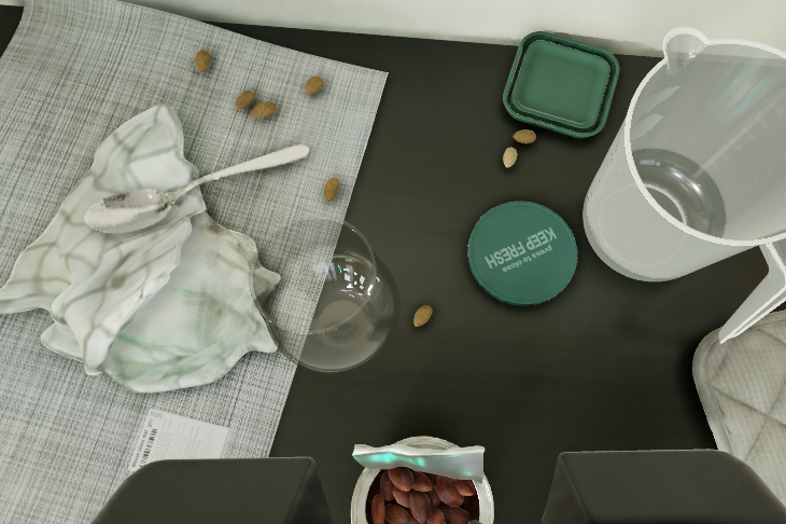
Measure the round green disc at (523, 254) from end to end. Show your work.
Physical span ≈ 8.8 cm
Edges: (483, 214), (560, 292)
Apparent span = √((560 − 483)² + (292 − 214)²) = 110 px
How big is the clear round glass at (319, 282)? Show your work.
Physical span ≈ 10.2 cm
Edges: (289, 221), (361, 366)
Apparent span = √((361 − 289)² + (366 − 221)²) = 162 px
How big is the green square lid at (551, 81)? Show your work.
Physical span ≈ 9.0 cm
Edges: (511, 69), (611, 99)
Apparent span = √((611 − 511)² + (99 − 69)²) = 104 px
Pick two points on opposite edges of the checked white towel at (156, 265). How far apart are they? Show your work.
Physical span ≈ 21.1 cm
Edges: (65, 198), (274, 351)
Apparent span = √((274 − 65)² + (351 − 198)²) = 259 px
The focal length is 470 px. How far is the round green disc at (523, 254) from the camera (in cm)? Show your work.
Depth = focal length × physical span / apparent span = 470 × 8.8 / 110 = 37.6 cm
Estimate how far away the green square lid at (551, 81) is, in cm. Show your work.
Depth = focal length × physical span / apparent span = 470 × 9.0 / 104 = 40.7 cm
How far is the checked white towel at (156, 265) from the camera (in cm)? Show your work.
Depth = focal length × physical span / apparent span = 470 × 21.1 / 259 = 38.3 cm
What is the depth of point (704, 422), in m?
0.357
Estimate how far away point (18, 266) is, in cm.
35.2
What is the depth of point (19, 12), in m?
0.414
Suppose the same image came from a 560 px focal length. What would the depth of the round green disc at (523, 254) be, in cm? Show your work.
Depth = focal length × physical span / apparent span = 560 × 8.8 / 110 = 44.8 cm
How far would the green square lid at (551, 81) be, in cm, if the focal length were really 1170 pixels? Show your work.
Depth = focal length × physical span / apparent span = 1170 × 9.0 / 104 = 101.2 cm
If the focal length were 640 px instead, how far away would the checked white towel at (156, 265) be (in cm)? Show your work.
Depth = focal length × physical span / apparent span = 640 × 21.1 / 259 = 52.1 cm
